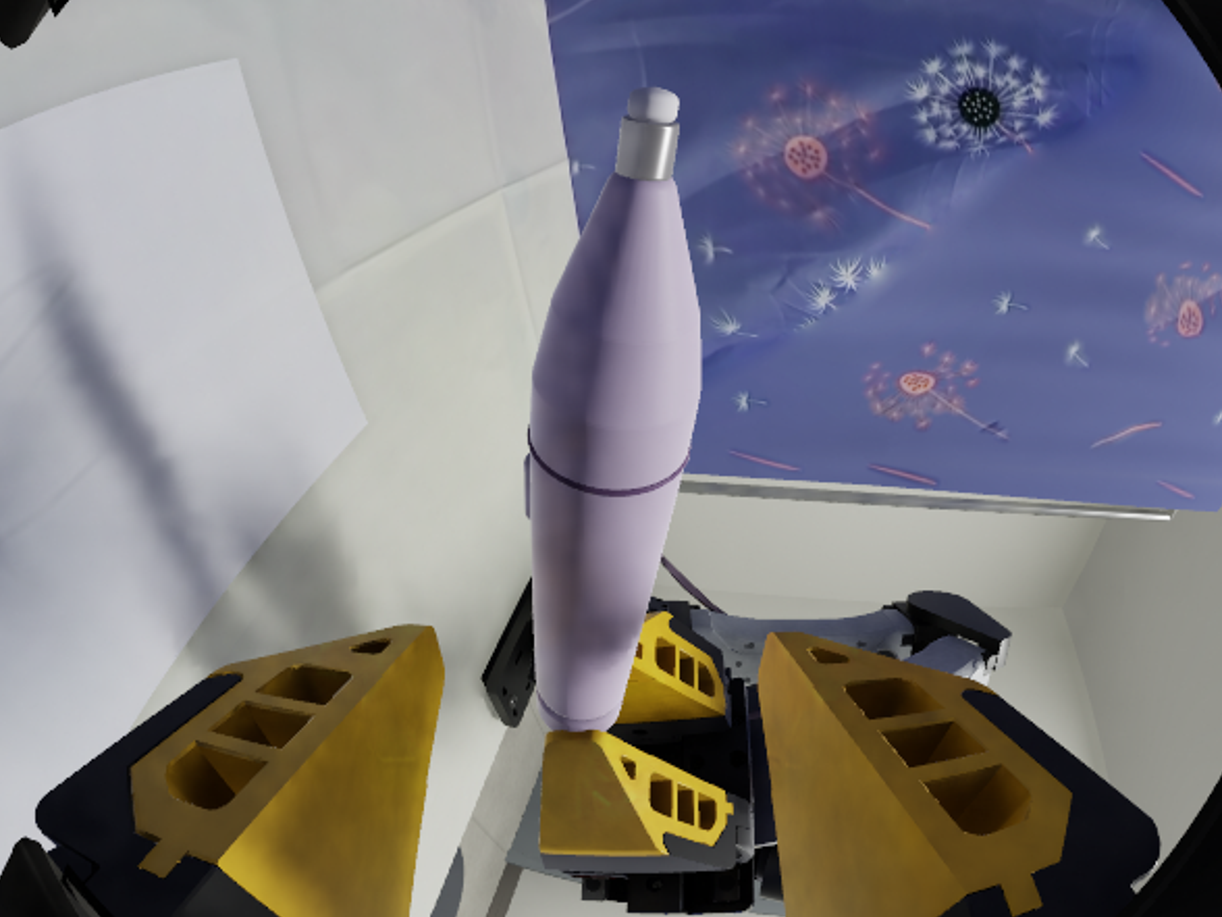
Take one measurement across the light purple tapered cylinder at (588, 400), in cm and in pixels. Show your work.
Real size: about 2.0 cm
Edge pixels: (530, 395), (696, 410)
Size in pixels = sqrt((696 - 530)^2 + (410 - 395)^2) = 167 px
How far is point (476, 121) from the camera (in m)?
0.365
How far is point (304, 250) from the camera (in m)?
0.235
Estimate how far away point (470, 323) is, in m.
0.398
